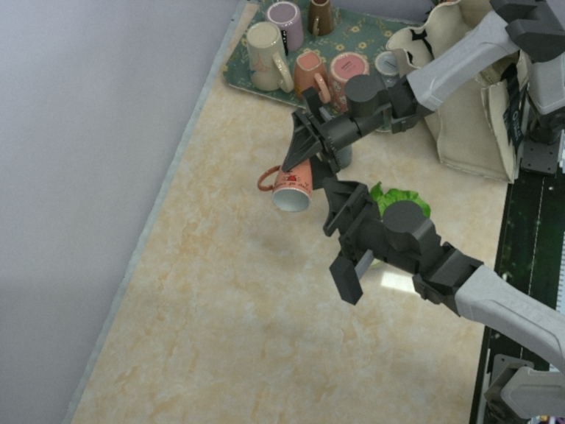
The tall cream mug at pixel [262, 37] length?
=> About 0.5 ft.
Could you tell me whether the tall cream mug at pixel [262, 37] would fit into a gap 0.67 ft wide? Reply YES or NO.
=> YES.
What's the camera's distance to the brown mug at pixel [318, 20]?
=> About 5.1 ft.
